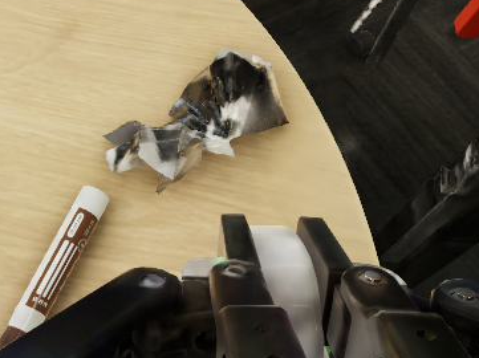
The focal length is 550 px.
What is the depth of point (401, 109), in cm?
125.0
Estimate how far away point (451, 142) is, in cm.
121.5
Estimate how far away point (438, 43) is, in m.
1.33
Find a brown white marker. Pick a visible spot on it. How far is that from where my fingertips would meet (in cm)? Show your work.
Where the fingertips would meet: pixel (268, 247), depth ~ 17.1 cm
Brown white marker: pixel (55, 264), depth ~ 31.0 cm
Ahead = object depth - fingertip depth = 31.0 - 17.1 = 13.9 cm
Right of the fingertips ~ -9.3 cm
Down from the fingertips ~ 1.8 cm
Total distance = sqrt(ahead**2 + right**2 + down**2) = sqrt(13.9**2 + (-9.3)**2 + 1.8**2) = 16.8 cm
